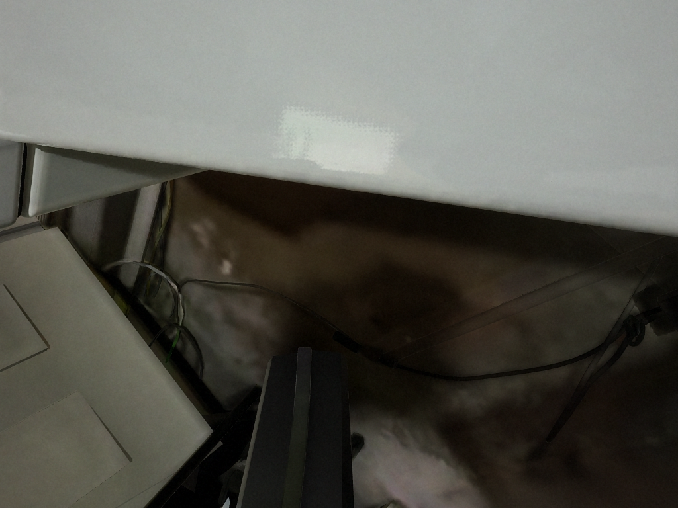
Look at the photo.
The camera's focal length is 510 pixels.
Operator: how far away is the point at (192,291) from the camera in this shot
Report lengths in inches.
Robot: 61.1 in
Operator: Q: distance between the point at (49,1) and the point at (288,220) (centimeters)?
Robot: 115.8 cm
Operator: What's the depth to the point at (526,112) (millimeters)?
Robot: 52 mm
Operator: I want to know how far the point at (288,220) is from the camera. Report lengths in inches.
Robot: 48.4 in
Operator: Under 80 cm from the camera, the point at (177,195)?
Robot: No
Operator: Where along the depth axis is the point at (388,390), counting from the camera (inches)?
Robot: 48.3 in
